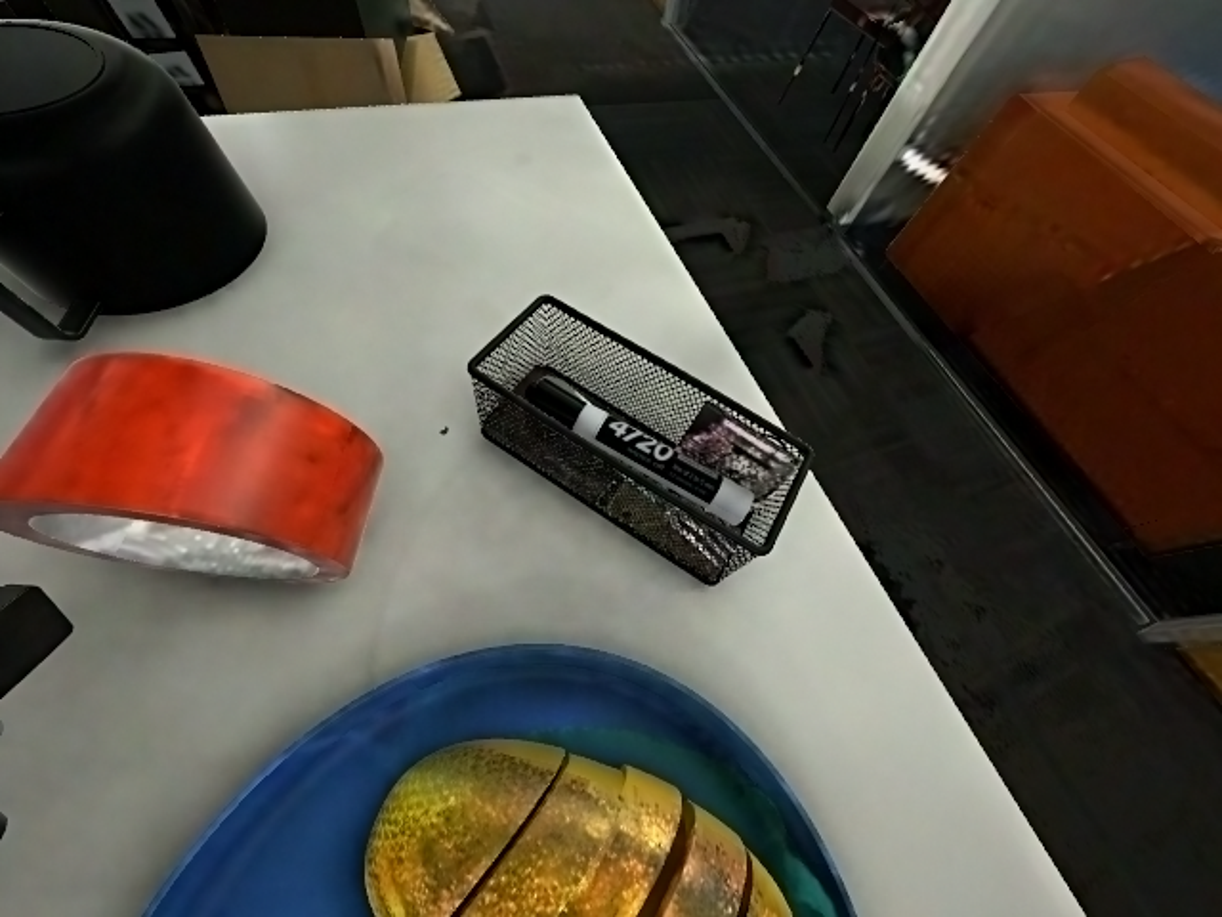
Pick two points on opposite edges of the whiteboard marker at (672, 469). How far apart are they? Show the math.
Actual size ~ 9.2 cm
Opposite edges: (577, 418), (748, 511)
Size in pixels = sqrt((748 - 577)**2 + (511 - 418)**2) = 195 px
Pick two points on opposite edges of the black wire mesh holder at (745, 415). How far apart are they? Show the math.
Actual size ~ 15.1 cm
Opposite edges: (480, 349), (781, 528)
Size in pixels = sqrt((781 - 480)**2 + (528 - 349)**2) = 350 px
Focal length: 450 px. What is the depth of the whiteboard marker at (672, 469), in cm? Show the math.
Distance from the camera = focal length * actual size / size in pixels = 450 * 9.2 / 195 = 21.2 cm
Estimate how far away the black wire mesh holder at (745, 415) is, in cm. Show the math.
Distance from the camera = focal length * actual size / size in pixels = 450 * 15.1 / 350 = 19.4 cm
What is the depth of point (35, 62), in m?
0.20
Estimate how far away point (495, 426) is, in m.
0.23
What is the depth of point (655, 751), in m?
0.19
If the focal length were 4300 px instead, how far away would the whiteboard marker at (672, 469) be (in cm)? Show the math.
Distance from the camera = focal length * actual size / size in pixels = 4300 * 9.2 / 195 = 202.9 cm
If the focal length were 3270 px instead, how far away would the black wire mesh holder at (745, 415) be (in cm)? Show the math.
Distance from the camera = focal length * actual size / size in pixels = 3270 * 15.1 / 350 = 141.1 cm
